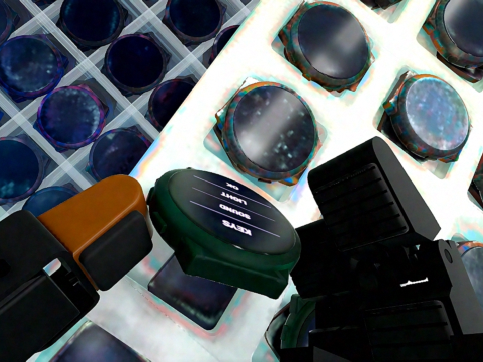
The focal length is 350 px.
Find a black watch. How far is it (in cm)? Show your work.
Location: (270, 147)
Endpoints: (225, 103), (311, 160)
Size in the image = sqrt((311 - 225)**2 + (160 - 103)**2) = 103 px
Real size ~ 5.5 cm
Depth = focal length * real size / size in the image = 350 * 5.5 / 103 = 18.7 cm
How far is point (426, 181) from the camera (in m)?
0.21
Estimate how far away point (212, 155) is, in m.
0.17
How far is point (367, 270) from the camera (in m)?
0.10
